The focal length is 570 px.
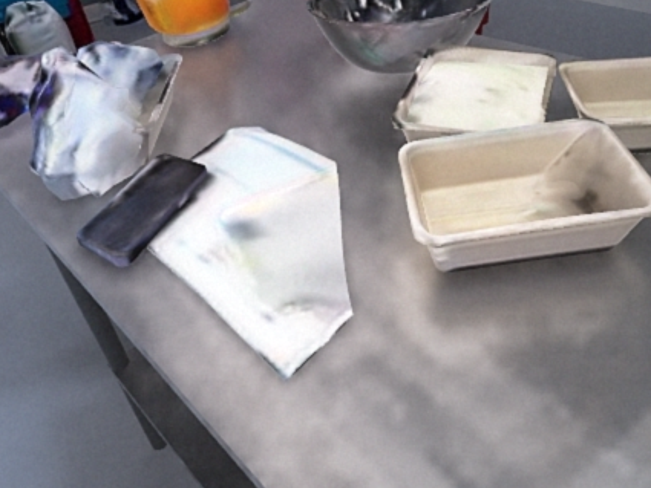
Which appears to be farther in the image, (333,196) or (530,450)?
(333,196)

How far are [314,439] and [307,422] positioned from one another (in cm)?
1.3

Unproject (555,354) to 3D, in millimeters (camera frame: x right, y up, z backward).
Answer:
(147, -71, -369)

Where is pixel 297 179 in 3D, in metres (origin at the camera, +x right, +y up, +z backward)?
(-0.028, 0.063, -0.552)

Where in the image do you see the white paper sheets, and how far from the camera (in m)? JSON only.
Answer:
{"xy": [271, 221], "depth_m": 0.504}

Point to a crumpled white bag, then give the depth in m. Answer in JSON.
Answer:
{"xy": [83, 153], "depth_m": 0.546}

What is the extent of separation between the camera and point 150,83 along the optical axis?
0.625 metres

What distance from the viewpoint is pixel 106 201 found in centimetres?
56.0

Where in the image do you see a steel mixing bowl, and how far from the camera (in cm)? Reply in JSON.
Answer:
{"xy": [372, 31], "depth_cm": 63.8}

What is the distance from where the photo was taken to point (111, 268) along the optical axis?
18.79 inches

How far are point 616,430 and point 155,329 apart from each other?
308 millimetres

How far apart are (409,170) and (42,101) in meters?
0.358

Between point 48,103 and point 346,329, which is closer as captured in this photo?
point 346,329

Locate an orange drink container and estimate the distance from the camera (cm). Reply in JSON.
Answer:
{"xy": [189, 22], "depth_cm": 85.1}

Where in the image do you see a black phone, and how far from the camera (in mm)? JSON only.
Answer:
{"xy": [134, 233], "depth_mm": 490}

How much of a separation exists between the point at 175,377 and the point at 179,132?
365 millimetres

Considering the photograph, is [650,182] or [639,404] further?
[650,182]

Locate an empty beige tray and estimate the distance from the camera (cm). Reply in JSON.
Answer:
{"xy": [644, 100], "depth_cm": 59.2}

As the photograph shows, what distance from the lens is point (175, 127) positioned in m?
0.672

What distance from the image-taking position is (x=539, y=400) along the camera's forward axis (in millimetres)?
344

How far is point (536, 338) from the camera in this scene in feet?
1.246

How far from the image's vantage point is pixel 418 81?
57.8cm

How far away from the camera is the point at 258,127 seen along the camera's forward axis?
2.117 feet
